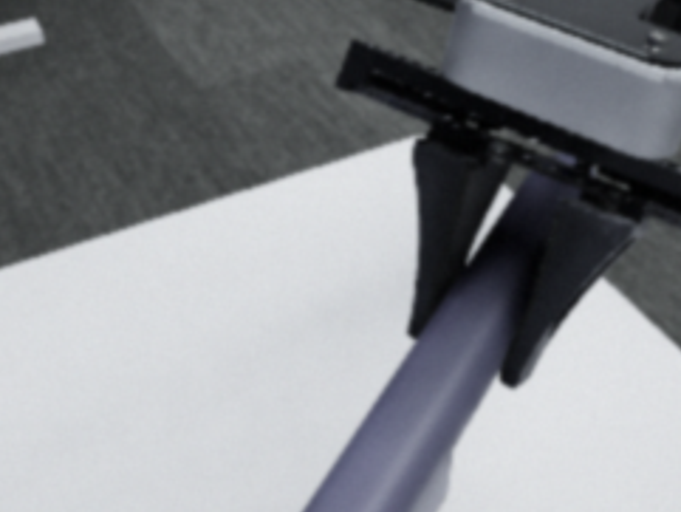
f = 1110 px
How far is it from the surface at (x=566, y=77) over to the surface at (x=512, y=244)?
about 119 mm
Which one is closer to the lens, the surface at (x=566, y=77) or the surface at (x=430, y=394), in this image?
the surface at (x=566, y=77)
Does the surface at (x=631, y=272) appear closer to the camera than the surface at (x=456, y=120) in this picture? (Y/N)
N
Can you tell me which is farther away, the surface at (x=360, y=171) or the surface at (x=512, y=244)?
the surface at (x=360, y=171)
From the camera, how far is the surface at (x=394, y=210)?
about 867 mm
